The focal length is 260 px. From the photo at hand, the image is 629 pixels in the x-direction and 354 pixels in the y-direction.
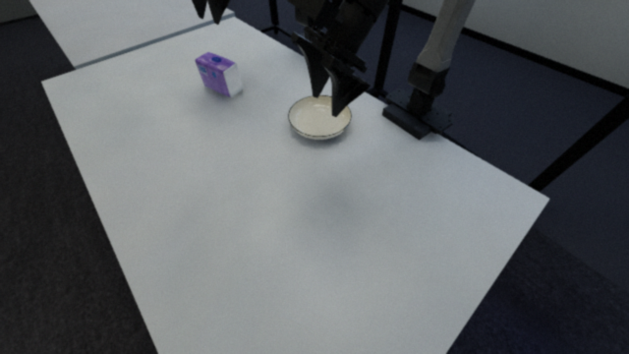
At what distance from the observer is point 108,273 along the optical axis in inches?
49.21

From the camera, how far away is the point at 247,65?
0.972 m

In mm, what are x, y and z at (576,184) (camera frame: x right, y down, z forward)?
(1553, 44, 1530)

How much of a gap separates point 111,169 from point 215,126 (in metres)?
0.285

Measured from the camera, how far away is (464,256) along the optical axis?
520 millimetres

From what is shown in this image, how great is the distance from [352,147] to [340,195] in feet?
0.522

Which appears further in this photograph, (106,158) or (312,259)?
(106,158)

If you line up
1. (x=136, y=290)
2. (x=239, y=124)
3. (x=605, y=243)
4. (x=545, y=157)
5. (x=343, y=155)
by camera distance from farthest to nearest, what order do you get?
(x=545, y=157) > (x=605, y=243) > (x=239, y=124) > (x=343, y=155) > (x=136, y=290)

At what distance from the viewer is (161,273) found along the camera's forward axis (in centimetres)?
50.7

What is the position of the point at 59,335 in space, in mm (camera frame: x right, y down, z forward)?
(-1083, 674, 1095)

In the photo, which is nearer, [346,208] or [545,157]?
[346,208]

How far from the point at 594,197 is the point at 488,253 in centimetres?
156.7

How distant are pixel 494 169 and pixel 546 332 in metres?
0.944

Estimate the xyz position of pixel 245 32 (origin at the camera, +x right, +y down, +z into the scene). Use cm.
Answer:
(-30.5, -63.4, 113.6)

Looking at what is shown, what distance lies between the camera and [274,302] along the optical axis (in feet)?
1.552

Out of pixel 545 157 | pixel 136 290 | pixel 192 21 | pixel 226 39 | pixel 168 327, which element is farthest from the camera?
pixel 545 157

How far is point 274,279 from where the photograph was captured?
0.497 meters

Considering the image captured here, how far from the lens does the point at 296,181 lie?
2.098 ft

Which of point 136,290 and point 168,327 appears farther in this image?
point 136,290

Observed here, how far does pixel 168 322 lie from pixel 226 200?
0.258 metres

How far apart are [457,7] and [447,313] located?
590 mm

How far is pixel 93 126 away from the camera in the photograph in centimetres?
77.4

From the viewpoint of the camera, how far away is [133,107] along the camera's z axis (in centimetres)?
82.6
